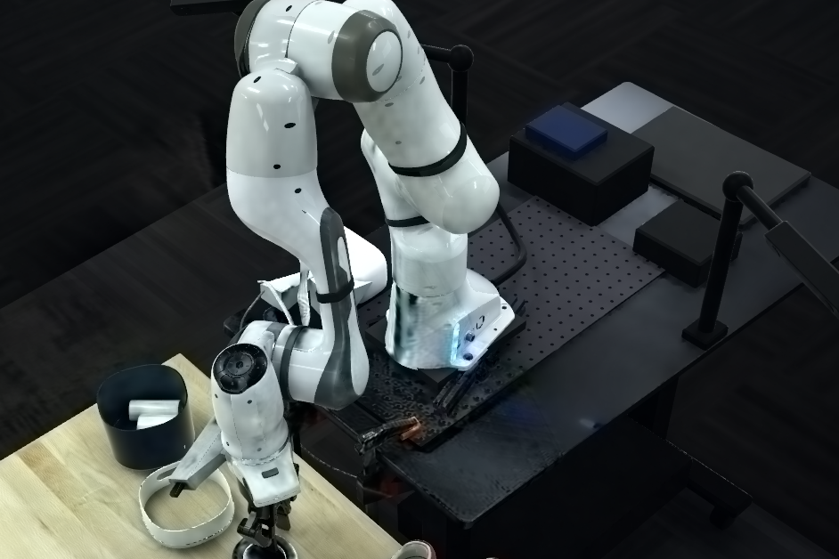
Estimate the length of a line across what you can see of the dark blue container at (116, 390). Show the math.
Physical size ≈ 16.3 cm
Opposite edges: (134, 366), (159, 467)
Size in the image = √((159 − 134)² + (467 − 366)²) = 104 px
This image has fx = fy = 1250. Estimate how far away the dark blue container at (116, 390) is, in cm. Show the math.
Distance from the camera = focal length × physical size ÷ size in the image = 1250 × 16.3 ÷ 104 = 195.9 cm
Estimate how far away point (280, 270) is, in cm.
352.5
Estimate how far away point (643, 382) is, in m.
2.00
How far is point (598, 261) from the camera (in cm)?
218.7
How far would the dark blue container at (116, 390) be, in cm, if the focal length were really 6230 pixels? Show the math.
Distance from the camera = focal length × physical size ÷ size in the image = 6230 × 16.3 ÷ 104 = 976.4 cm
